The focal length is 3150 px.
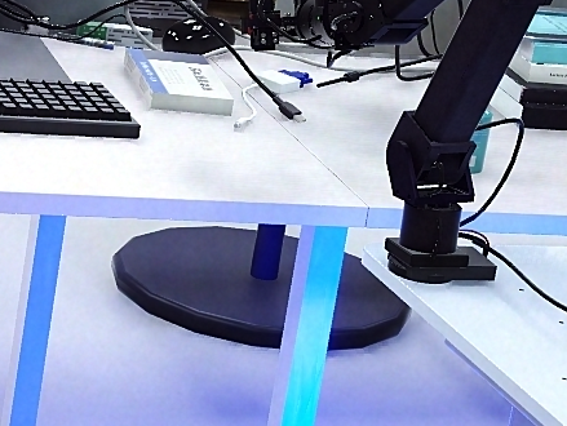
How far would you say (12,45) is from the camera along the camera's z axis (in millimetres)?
3820

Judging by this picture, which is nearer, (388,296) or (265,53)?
(265,53)

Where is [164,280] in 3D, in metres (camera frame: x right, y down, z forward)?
(-0.199, 0.113, 5.281)

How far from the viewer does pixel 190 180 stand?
11.306 feet

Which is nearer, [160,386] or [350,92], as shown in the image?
[350,92]

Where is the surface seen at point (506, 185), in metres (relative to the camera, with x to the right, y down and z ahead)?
(0.257, -0.032, 3.622)

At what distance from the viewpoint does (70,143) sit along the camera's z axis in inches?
137.86

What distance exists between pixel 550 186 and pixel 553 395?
2.172ft

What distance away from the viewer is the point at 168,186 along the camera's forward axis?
341.1 centimetres

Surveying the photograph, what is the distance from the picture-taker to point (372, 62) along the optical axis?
405.0 cm

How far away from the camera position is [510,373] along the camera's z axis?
3.058m

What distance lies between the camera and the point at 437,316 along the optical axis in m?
3.193

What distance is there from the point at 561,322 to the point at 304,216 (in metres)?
0.351

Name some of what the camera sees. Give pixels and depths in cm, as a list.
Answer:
- white box (164, 88): 369.8 cm

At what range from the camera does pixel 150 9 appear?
3.977 m

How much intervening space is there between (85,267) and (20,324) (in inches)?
32.54

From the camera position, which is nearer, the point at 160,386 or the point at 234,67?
the point at 234,67

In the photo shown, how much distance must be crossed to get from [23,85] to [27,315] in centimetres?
101.7
